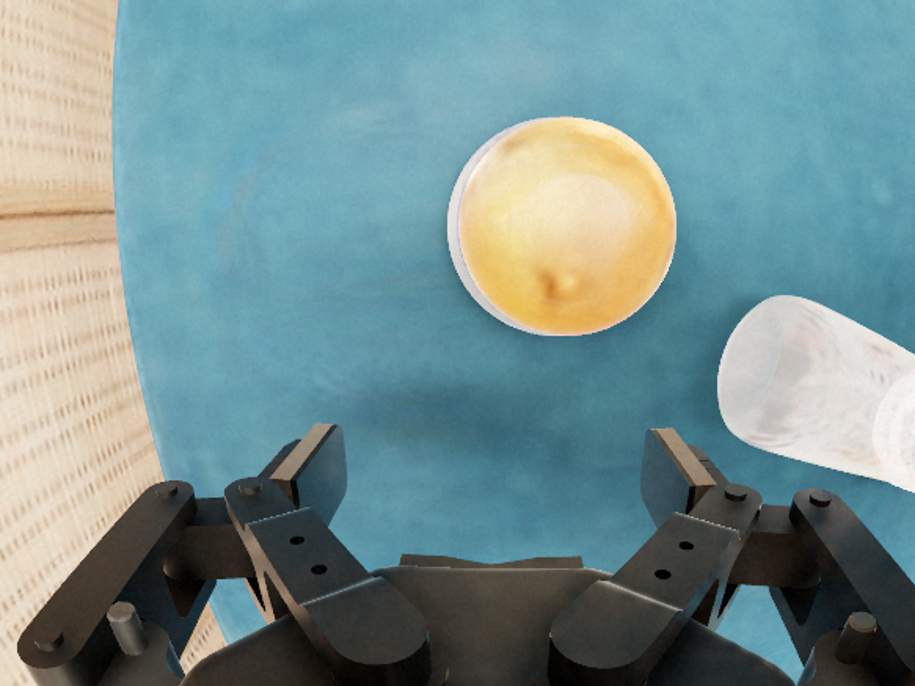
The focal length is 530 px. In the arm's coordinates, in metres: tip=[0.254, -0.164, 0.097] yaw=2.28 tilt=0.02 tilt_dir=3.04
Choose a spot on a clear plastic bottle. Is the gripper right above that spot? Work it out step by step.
Clear plastic bottle: pixel (826, 405)
Going straight down, the gripper lands at: (492, 385)
Offset right in the picture ~ 0.113 m
Offset up in the picture ~ 0.010 m (as if seen from straight overhead; perspective puts the point's pixel below the landing spot)
Picture right, in the arm's axes = (cos(yaw), sin(yaw)) = (cos(2.28), sin(2.28)) = (-0.651, 0.759)
Picture up, in the arm's axes = (-sin(yaw), cos(yaw)) = (-0.759, -0.651)
Move = offset right * picture right + offset up * picture up = 0.113 * (-0.651, 0.759) + 0.010 * (-0.759, -0.651) = (-0.081, 0.079) m
Target = tip + move = (0.254, -0.164) + (-0.081, 0.079) = (0.173, -0.085) m
Distance to move = sqrt((-0.081)**2 + 0.079**2) = 0.113 m
Lined up (within 0.02 m)? 0.113 >= 0.02, so no
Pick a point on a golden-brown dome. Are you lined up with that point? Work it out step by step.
Golden-brown dome: pixel (609, 228)
Going straight down, the gripper lands at: (492, 385)
Offset right in the picture ~ 0.035 m
Offset up in the picture ~ 0.065 m
Picture right, in the arm's axes = (cos(yaw), sin(yaw)) = (cos(2.28), sin(2.28)) = (-0.651, 0.759)
Picture up, in the arm's axes = (-sin(yaw), cos(yaw)) = (-0.759, -0.651)
Move = offset right * picture right + offset up * picture up = 0.035 * (-0.651, 0.759) + 0.065 * (-0.759, -0.651) = (-0.072, -0.016) m
Target = tip + move = (0.254, -0.164) + (-0.072, -0.016) = (0.182, -0.180) m
Distance to move = sqrt((-0.072)**2 + (-0.016)**2) = 0.074 m
Lined up (within 0.02 m)? 0.074 >= 0.02, so no
